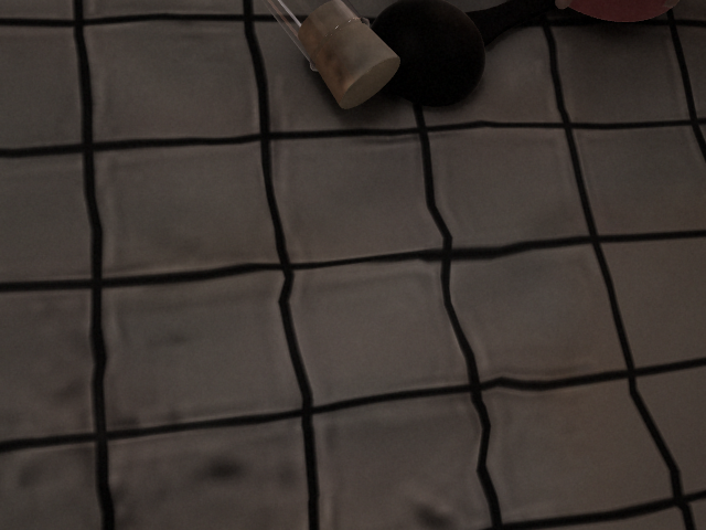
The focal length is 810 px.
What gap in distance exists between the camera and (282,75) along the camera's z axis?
0.767ft

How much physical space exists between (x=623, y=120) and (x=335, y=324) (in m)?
0.119

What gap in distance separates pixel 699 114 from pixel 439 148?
3.69 inches

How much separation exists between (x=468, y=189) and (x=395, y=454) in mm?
80

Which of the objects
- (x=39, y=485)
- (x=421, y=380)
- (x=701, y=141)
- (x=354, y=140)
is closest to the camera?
(x=39, y=485)

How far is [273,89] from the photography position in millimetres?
231

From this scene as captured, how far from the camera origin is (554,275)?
9.17 inches

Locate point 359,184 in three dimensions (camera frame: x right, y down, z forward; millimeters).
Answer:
(2, -23, 228)

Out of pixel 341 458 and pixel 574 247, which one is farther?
pixel 574 247

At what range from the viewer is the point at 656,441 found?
0.224 meters

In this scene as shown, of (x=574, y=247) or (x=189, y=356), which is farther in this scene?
(x=574, y=247)

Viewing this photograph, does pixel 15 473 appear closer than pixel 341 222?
Yes

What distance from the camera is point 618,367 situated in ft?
0.750

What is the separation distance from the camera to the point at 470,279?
225 millimetres

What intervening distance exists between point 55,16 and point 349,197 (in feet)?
0.314

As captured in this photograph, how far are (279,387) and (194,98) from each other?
0.084m

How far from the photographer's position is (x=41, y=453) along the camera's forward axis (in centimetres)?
18.5

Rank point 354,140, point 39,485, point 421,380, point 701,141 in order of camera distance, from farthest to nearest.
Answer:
point 701,141
point 354,140
point 421,380
point 39,485

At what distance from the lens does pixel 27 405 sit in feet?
0.621

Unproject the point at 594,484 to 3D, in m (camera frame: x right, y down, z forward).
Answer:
(0.064, 0.058, 0.216)

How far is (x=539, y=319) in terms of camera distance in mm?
227

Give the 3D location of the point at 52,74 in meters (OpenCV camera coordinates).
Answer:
(-0.081, -0.051, 0.218)

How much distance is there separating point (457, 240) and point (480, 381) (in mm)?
41
